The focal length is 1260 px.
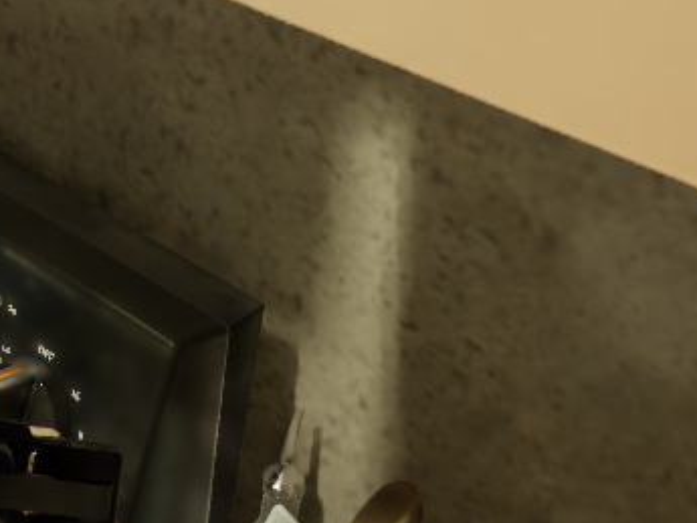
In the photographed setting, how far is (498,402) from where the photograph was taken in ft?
1.890

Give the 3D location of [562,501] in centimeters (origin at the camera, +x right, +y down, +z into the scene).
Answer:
(9.4, 10.6, 57.7)

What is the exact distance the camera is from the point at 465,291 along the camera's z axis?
563 mm

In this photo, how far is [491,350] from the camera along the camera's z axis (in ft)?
1.860

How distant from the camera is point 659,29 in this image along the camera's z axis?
0.534 feet

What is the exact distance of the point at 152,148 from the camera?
2.102ft

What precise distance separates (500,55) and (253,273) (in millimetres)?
463

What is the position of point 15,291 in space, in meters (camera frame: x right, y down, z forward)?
(-0.156, 0.014, 0.578)

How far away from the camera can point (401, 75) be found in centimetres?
53.9

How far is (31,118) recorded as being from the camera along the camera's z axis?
687mm

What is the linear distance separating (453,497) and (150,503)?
0.145 metres

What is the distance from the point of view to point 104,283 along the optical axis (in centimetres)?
56.1

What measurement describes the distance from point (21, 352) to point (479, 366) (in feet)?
0.696

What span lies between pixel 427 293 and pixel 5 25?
0.924 feet

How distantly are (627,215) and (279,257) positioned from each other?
0.594 ft

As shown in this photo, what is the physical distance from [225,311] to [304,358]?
0.232ft

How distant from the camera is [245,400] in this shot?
2.025ft

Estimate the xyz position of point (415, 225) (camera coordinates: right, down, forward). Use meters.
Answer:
(0.029, -0.016, 0.565)
